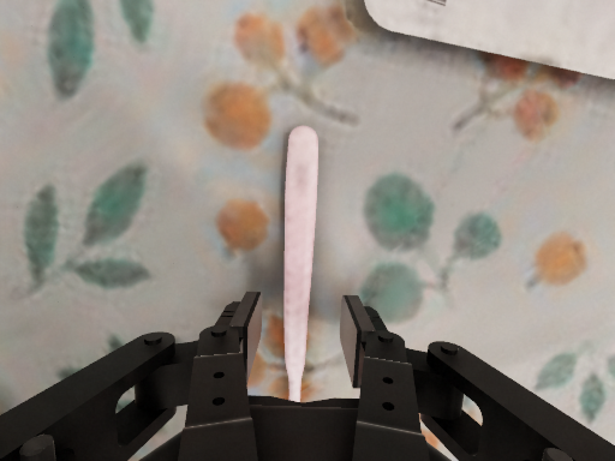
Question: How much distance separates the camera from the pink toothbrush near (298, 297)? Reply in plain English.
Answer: Looks like 15.1 cm.

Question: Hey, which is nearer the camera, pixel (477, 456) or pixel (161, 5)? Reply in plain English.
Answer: It looks like pixel (477, 456) is nearer.

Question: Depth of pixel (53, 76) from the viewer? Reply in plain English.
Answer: Roughly 14.1 cm.

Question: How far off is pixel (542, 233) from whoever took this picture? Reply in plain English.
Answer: I'd say 15.7 cm.

